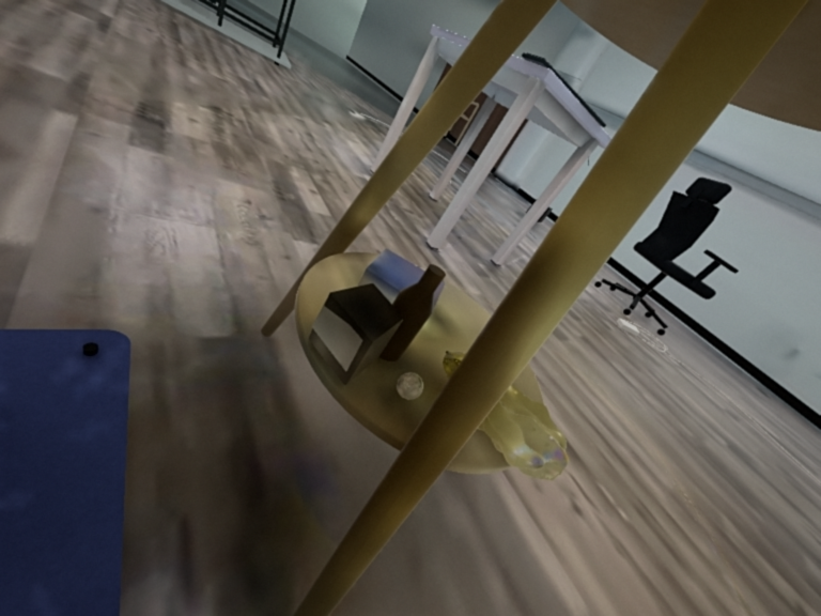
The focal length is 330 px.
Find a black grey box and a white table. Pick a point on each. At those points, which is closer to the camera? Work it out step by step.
Black grey box: pixel (357, 335), depth ≈ 29.5 cm
White table: pixel (562, 116), depth ≈ 133.8 cm
Comparison: 29.5 < 133.8
Closer: black grey box
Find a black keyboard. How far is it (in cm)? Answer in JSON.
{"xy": [540, 59], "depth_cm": 111.1}
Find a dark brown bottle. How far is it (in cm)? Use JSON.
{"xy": [415, 311], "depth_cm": 33.7}
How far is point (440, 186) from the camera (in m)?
2.219
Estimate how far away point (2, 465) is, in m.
0.336
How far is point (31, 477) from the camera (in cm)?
34.0
